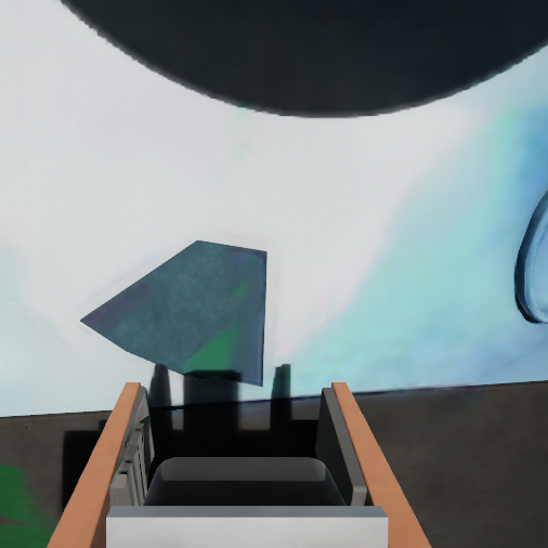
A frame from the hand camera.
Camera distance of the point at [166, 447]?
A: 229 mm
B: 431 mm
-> A: 229 mm
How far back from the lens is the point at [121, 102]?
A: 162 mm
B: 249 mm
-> A: 162 mm
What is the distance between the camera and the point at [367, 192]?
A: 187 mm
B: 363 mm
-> A: 187 mm
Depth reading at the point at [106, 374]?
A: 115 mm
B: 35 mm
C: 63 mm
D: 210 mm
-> D: 210 mm
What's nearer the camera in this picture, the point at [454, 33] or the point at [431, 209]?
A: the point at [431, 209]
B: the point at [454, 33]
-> B: the point at [454, 33]
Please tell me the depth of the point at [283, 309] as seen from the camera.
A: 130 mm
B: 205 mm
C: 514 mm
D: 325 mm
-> B: 205 mm
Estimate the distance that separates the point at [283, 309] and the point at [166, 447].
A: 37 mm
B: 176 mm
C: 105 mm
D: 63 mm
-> C: 105 mm
